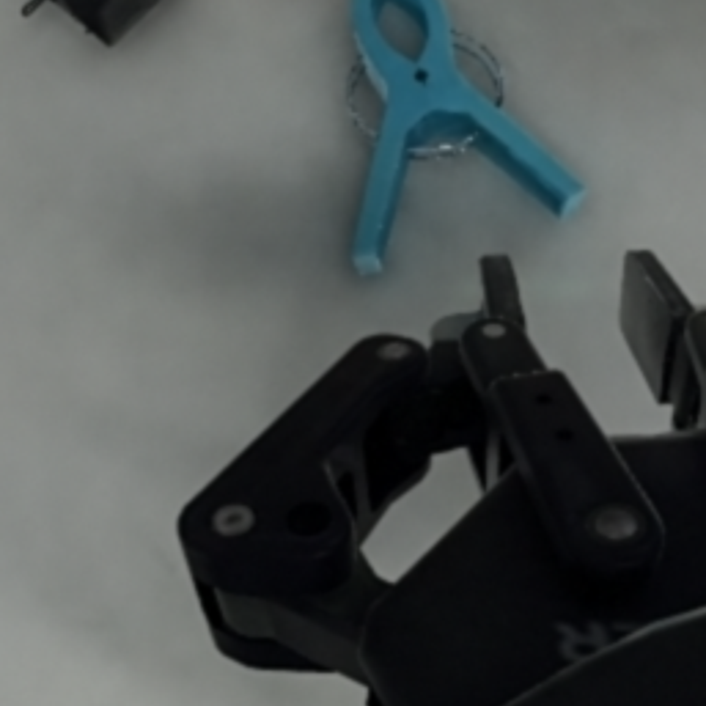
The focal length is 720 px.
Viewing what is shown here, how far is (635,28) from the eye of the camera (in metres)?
0.25

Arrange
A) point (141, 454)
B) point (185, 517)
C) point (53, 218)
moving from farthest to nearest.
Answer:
1. point (53, 218)
2. point (141, 454)
3. point (185, 517)

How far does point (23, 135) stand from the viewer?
28.4 centimetres

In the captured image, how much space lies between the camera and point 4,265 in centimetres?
27.5

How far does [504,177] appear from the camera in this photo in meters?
0.25

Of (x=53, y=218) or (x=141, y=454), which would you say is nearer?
(x=141, y=454)

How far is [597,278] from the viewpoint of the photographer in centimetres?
23.9

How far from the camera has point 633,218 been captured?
240 millimetres

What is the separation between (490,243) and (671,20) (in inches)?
4.91

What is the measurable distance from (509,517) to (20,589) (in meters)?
0.23

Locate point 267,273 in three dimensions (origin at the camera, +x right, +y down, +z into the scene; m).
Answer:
(-0.031, -0.028, 0.257)

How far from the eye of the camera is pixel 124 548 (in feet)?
0.82

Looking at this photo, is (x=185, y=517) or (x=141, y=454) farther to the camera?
(x=141, y=454)

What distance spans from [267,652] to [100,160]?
0.768ft

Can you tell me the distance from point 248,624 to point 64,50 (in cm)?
28.5

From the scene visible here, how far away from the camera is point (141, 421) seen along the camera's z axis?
0.26 metres

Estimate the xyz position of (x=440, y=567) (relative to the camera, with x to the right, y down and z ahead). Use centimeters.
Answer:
(1.0, 2.6, 8.5)
